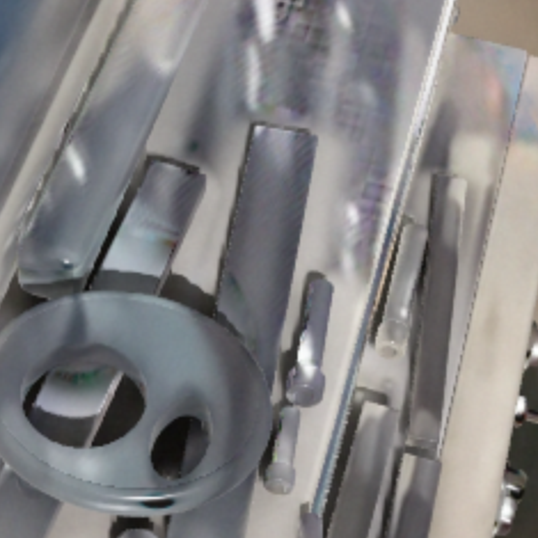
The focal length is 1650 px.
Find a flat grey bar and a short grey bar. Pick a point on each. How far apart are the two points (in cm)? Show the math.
Flat grey bar: at (264, 298), depth ≈ 43.2 cm
Short grey bar: at (154, 232), depth ≈ 44.2 cm
Offset across the image ≈ 3.4 cm
Depth offset = 44.2 − 43.2 = 1.0 cm
Total distance = √(offset across the image² + depth offset²) = √(3.4² + 1.0²) = 3.5 cm
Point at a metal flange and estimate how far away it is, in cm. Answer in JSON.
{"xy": [165, 365], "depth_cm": 39.9}
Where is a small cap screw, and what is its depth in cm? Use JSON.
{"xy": [317, 317], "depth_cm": 42.7}
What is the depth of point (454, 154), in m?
0.822
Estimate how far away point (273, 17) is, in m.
0.508
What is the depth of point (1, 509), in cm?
38.8
